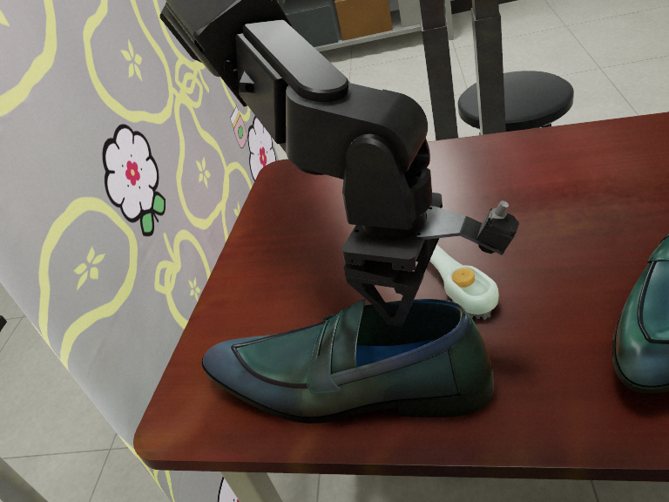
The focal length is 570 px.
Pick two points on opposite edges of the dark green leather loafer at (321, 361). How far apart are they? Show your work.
Physical size ≈ 30.1 cm
Edge pixels: (203, 367), (488, 354)
Apparent size = sqrt((488 - 203)^2 + (367 - 354)^2) = 285 px
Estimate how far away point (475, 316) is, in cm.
64.4
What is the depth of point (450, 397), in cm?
53.2
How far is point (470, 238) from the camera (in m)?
0.473
